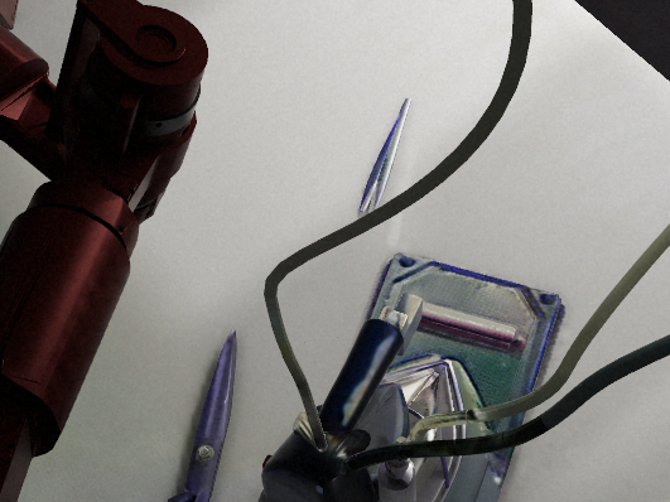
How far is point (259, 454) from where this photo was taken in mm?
1357

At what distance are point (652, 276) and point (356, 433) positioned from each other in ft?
1.173

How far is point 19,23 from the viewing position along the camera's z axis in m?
1.588

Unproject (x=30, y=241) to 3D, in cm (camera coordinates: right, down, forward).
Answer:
(-16.6, -0.5, 90.3)

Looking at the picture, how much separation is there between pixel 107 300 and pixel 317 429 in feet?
0.831

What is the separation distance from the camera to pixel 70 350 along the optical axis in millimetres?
873

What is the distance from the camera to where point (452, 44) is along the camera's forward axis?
1537 mm

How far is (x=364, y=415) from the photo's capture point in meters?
1.276

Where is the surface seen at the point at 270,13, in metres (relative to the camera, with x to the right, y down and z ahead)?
(-0.061, -0.226, 1.571)

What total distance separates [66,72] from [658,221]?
61.7cm

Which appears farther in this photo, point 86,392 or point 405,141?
point 405,141

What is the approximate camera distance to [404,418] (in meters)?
1.279

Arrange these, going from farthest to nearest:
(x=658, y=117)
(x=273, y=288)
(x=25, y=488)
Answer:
(x=658, y=117) > (x=25, y=488) > (x=273, y=288)

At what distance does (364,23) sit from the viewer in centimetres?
155.6

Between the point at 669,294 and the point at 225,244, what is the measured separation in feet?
1.268

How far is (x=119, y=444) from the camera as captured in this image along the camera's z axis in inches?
53.97

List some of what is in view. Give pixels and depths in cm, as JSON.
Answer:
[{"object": "purple scissors", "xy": [205, 479], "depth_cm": 133.7}, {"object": "dark iron cable", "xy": [381, 457], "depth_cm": 113.3}, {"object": "hanging cord", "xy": [352, 228], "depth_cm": 84.9}, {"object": "metal tweezers", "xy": [377, 183], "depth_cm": 146.5}]

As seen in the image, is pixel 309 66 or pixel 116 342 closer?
pixel 116 342
